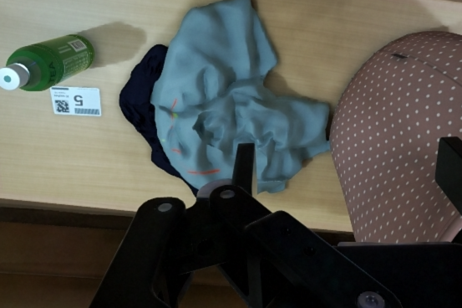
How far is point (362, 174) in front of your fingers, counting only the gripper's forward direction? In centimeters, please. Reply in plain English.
Along the gripper's pointing direction, point (362, 174) lies ahead of the fingertips by 36.9 centimeters.
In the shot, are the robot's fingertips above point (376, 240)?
Yes.
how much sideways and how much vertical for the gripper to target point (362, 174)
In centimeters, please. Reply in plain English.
The gripper is lined up with point (362, 174) once it moves 11.2 centimeters right and 22.1 centimeters down.
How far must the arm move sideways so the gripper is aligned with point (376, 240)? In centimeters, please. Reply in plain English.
Seen from the wrist camera, point (376, 240) is offset from the fingertips by 10.7 centimeters right.
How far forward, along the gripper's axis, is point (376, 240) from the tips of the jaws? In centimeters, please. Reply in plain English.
Projected onto the approach axis, the distance from the fingertips to point (376, 240) comes to 25.4 centimeters.
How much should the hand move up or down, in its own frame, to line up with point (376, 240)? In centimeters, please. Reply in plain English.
Looking through the wrist camera, the vertical separation between the gripper's forward line and point (376, 240) is 25.3 centimeters down.
